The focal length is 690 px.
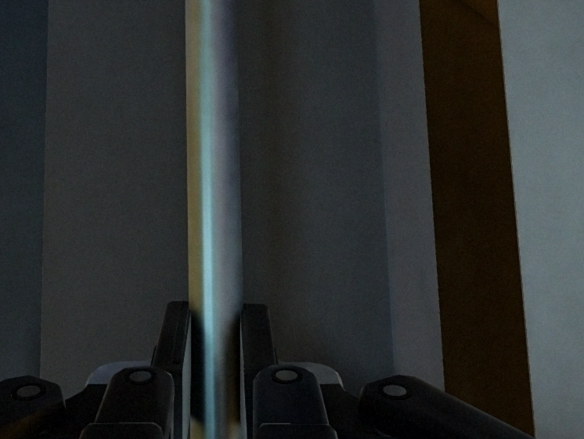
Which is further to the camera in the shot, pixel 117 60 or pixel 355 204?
pixel 117 60

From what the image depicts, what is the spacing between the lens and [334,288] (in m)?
0.178

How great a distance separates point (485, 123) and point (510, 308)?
0.148 m

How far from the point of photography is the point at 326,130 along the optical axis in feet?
0.613

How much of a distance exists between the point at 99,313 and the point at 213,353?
10.2 centimetres

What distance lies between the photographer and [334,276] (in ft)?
0.585

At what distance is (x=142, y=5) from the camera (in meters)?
0.249

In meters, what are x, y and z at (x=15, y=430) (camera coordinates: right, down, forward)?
(-0.044, 0.034, 0.106)

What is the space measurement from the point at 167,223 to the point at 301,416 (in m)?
0.126

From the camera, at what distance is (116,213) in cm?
24.3

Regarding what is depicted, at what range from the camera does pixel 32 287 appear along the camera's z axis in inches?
16.10

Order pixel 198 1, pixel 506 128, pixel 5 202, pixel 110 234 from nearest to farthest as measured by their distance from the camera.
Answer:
pixel 198 1 < pixel 110 234 < pixel 5 202 < pixel 506 128

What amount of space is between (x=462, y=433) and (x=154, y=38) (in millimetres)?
181

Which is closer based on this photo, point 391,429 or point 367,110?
point 391,429

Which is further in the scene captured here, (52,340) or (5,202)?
(5,202)

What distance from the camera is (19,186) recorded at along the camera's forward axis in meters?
0.435

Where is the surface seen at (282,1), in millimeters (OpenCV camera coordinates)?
(-3, -63, 204)

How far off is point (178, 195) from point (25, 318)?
0.775 feet

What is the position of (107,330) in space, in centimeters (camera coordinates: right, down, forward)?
(-6.5, 3.9, 23.7)

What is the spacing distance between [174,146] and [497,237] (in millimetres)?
390

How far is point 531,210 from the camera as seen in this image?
201 mm

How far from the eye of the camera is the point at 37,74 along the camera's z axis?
1.433 feet

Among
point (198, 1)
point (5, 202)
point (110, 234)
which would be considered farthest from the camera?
point (5, 202)
